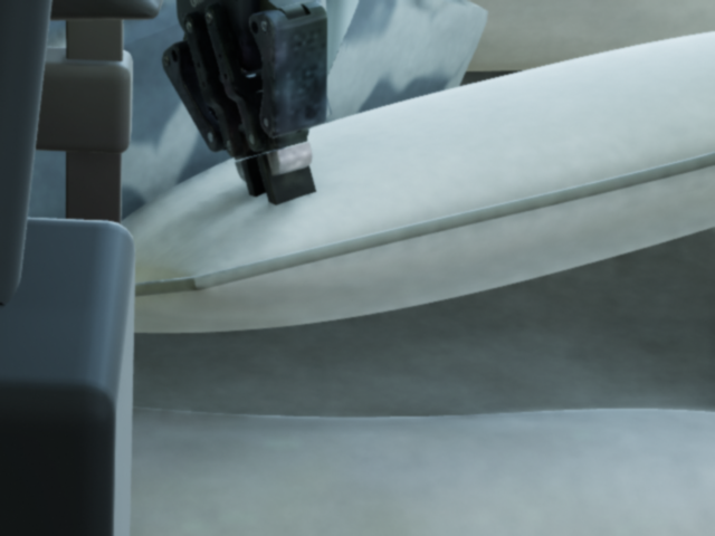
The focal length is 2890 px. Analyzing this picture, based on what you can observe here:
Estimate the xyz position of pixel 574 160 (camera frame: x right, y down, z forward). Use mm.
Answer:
(101, -50, 1347)

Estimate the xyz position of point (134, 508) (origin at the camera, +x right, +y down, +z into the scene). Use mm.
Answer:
(-98, 106, 1267)

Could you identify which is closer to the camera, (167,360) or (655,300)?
(167,360)

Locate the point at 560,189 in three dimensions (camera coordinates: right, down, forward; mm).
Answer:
(94, -36, 1338)

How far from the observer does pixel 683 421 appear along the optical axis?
1357 millimetres

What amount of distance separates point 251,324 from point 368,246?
0.102 m

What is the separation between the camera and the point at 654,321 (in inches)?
64.92

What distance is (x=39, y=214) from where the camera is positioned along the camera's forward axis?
1375 millimetres

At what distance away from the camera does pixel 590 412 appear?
1365 mm

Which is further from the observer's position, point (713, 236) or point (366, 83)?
point (713, 236)

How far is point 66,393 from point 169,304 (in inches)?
29.80

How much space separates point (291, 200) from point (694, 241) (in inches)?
19.58

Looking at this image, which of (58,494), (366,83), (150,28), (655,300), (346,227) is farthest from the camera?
(655,300)

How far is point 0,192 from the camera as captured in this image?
0.579 meters

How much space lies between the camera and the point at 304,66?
4.139ft

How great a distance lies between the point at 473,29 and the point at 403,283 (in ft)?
0.940

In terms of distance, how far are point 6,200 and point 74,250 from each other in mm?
22

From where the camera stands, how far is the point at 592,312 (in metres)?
1.651

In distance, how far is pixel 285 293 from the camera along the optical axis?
4.214 feet

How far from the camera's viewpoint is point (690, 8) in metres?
1.862

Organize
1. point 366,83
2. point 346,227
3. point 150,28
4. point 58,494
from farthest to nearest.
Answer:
1. point 366,83
2. point 150,28
3. point 346,227
4. point 58,494

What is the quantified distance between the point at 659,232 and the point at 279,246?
0.231m

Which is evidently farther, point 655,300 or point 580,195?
point 655,300
